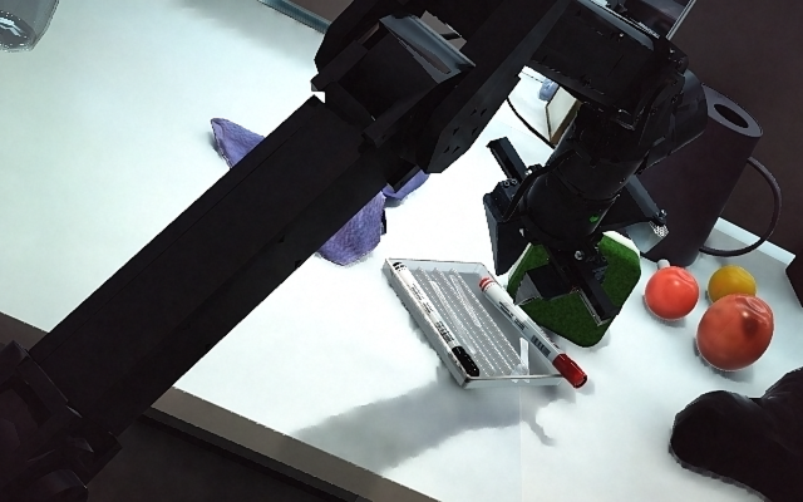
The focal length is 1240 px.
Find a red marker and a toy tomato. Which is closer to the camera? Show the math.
Red marker: at (540, 340), depth ~ 108.1 cm
Toy tomato: at (722, 330), depth ~ 121.8 cm
Comparison: 108.1 < 121.8
Closer to the camera: red marker
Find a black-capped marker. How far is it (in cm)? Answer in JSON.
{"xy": [443, 330], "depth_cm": 102.9}
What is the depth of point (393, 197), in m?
1.210
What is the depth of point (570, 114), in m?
1.493
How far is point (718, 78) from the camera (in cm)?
143.6
